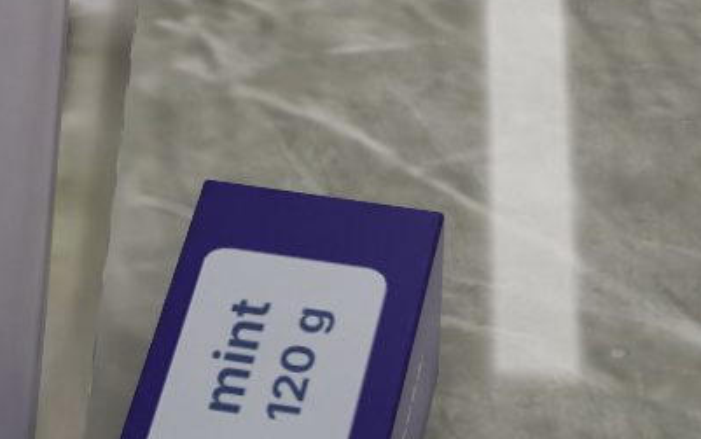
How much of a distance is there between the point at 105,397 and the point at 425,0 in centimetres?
12.6

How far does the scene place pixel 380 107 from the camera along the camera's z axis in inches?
22.21

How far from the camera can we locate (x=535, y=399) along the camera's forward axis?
51.0cm

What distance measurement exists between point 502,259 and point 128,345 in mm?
74

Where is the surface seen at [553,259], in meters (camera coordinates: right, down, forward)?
(0.039, 0.008, 0.535)

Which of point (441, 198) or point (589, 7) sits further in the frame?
point (589, 7)

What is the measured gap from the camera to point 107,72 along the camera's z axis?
0.590 m

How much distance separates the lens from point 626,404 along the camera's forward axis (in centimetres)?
50.9

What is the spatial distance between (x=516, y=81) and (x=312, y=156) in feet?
0.155

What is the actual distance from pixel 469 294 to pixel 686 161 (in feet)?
0.188

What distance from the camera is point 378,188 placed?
0.548 m

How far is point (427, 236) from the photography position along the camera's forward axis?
47.9cm

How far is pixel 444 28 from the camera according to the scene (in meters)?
0.581

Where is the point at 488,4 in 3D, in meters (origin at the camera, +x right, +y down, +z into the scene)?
(0.029, -0.045, 0.587)

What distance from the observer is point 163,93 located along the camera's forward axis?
0.566 meters

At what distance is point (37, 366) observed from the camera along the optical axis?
20.69 inches

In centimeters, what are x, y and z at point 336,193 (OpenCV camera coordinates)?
(-0.3, -0.5, 54.7)

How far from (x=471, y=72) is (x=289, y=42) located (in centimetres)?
3.8
